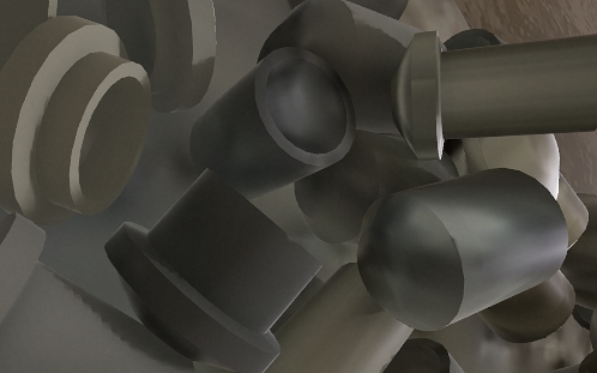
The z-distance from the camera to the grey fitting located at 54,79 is 0.086m.
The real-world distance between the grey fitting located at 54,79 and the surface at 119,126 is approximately 0.031m.
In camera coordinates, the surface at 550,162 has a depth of 0.167m.
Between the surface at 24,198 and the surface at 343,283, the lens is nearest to the surface at 24,198.
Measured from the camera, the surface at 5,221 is 0.080m away.
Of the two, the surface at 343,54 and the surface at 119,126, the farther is the surface at 343,54.
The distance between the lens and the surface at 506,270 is 0.117m.
